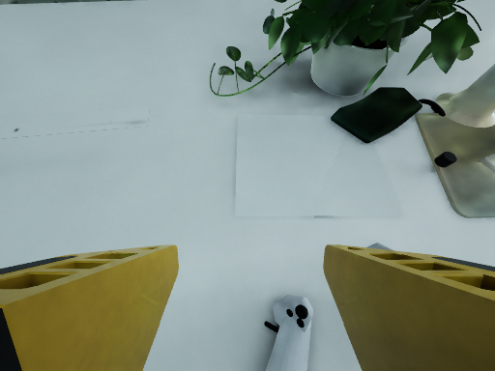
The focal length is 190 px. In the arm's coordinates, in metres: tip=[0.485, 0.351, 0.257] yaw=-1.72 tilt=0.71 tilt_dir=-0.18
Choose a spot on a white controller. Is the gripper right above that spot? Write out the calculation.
White controller: at (290, 341)
Spot straight below the gripper: (244, 278)
Offset right in the image: about 0.053 m
Offset up in the image: about -0.067 m
Image right, in the arm's axes = (cos(yaw), sin(yaw)) = (cos(-1.72), sin(-1.72)) = (-0.149, -0.989)
Image up, in the arm's axes = (-sin(yaw), cos(yaw)) = (0.989, -0.149)
Move = offset right * image right + offset up * image up = 0.053 * (-0.149, -0.989) + (-0.067) * (0.989, -0.149) = (-0.074, -0.042) m
New position = tip + move = (0.485, 0.351) + (-0.074, -0.042) = (0.411, 0.309) m
Length of the move = sqrt((-0.074)^2 + (-0.042)^2) = 0.085 m
Lined up (within 0.02 m)? 0.085 >= 0.02, so no
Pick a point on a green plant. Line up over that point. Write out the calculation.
Green plant: at (344, 28)
Spot straight below the gripper: (244, 278)
Offset right in the image: about 0.157 m
Offset up in the image: about 0.360 m
Image right, in the arm's axes = (cos(yaw), sin(yaw)) = (cos(-1.72), sin(-1.72)) = (-0.149, -0.989)
Image up, in the arm's axes = (-sin(yaw), cos(yaw)) = (0.989, -0.149)
Move = offset right * image right + offset up * image up = 0.157 * (-0.149, -0.989) + 0.360 * (0.989, -0.149) = (0.333, -0.209) m
New position = tip + move = (0.485, 0.351) + (0.333, -0.209) = (0.818, 0.142) m
Length of the move = sqrt(0.333^2 + (-0.209)^2) = 0.393 m
Already lined up (within 0.02 m)? 0.393 >= 0.02, so no
